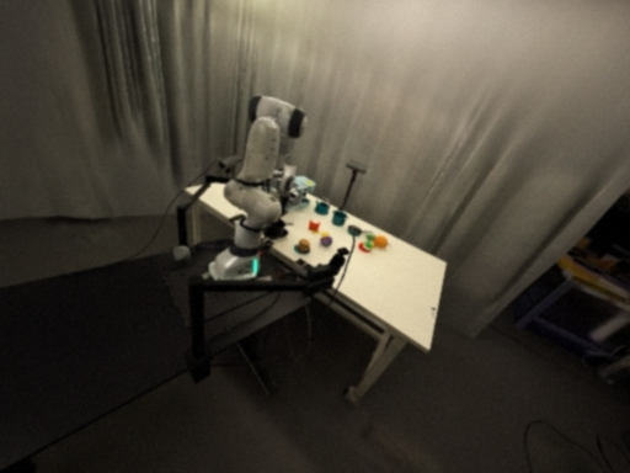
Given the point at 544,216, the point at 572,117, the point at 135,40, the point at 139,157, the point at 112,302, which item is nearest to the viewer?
the point at 112,302

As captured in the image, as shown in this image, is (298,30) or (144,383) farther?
(298,30)

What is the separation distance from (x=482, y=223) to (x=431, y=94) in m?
1.03

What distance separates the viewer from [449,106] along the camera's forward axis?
152.2 centimetres

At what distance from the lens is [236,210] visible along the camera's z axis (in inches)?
62.20

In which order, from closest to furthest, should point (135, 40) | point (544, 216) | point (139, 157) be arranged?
point (544, 216)
point (135, 40)
point (139, 157)

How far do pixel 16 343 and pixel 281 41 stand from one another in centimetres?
243.8

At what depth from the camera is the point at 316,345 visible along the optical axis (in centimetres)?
172.4

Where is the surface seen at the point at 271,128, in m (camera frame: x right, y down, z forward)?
(-0.143, -0.353, 0.730)

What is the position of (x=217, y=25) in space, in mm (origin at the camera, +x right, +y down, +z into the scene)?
(-832, -1795, 1896)

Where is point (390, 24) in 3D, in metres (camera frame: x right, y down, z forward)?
(0.527, -1.479, 1.552)

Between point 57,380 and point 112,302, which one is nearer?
point 57,380

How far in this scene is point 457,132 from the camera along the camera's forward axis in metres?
1.53

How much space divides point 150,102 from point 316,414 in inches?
110.89

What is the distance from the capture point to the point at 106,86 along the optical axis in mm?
1834

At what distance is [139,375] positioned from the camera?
64.4 cm

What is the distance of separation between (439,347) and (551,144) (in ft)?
5.65

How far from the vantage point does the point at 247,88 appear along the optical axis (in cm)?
214.9

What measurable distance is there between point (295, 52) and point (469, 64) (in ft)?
4.43

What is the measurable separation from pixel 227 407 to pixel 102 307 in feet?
2.98

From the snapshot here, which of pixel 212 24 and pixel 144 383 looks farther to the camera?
pixel 212 24

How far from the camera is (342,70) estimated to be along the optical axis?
1825 millimetres

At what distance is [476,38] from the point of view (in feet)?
4.43
